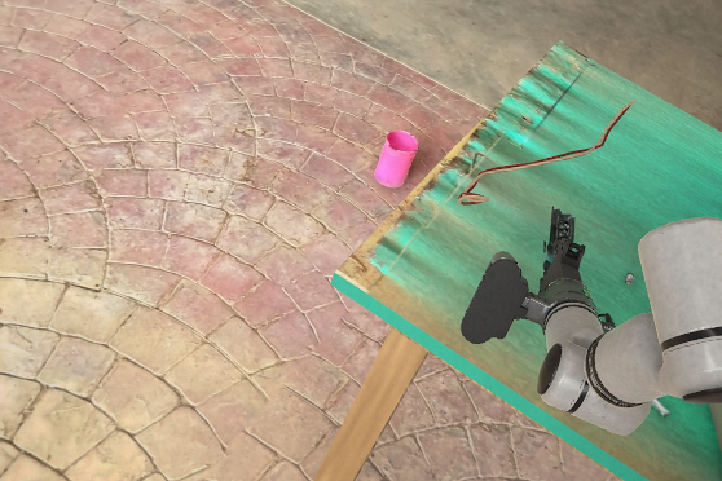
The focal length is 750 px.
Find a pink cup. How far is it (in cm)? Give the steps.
Location: (403, 153)
Edges: (387, 187), (406, 132)
Apparent span = √((406 - 387)² + (187 - 132)²) = 58 px
Physical span ≈ 17.7 cm
Depth = focal length · physical span / apparent span = 750 · 17.7 / 58 = 228.9 cm
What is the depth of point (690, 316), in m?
0.447
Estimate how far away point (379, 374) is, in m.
1.114
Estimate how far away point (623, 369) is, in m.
0.530
